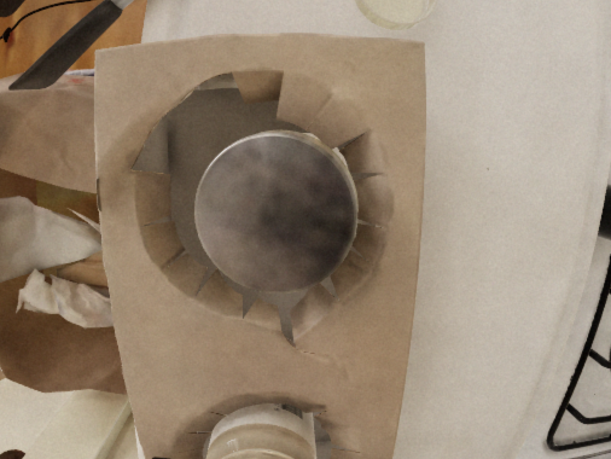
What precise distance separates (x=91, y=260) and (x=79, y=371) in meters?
0.14

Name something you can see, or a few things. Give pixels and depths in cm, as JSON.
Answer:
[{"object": "white paper", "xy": [28, 234], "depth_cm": 36.9}, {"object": "jar", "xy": [268, 428], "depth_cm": 13.5}, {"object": "crumpled tissue", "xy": [73, 296], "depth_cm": 41.5}]

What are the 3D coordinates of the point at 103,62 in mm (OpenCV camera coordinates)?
(-64, -55, 111)

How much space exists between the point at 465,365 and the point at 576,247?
10.4 centimetres

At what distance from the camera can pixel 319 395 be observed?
0.459 ft

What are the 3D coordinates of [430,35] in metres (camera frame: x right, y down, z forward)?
(0.066, -0.102, 0.188)

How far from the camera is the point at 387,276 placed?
132 millimetres

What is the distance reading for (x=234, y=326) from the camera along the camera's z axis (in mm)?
133

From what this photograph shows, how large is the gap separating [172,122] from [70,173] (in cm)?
17.4

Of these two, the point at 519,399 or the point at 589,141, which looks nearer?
the point at 589,141

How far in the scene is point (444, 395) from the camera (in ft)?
0.76

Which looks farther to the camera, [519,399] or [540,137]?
[519,399]

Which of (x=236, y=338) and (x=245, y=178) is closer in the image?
(x=245, y=178)

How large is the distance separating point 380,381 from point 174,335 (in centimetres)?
7.7

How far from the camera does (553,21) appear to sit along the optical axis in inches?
7.36

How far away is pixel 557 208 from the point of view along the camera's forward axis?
210 mm

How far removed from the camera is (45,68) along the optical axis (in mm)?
169

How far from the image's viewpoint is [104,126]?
0.12 m
